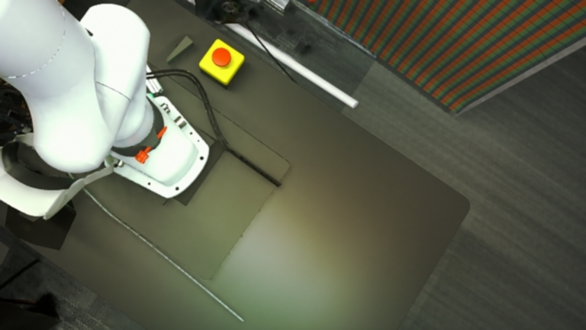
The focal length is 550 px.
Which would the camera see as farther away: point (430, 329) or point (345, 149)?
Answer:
Point (430, 329).
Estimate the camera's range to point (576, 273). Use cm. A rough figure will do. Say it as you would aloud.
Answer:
Two hundred ten centimetres.
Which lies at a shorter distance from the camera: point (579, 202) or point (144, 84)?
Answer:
Point (144, 84).
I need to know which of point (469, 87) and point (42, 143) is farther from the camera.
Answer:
Point (469, 87).
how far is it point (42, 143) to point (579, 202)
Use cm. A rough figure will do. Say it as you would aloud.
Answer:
Two hundred three centimetres.
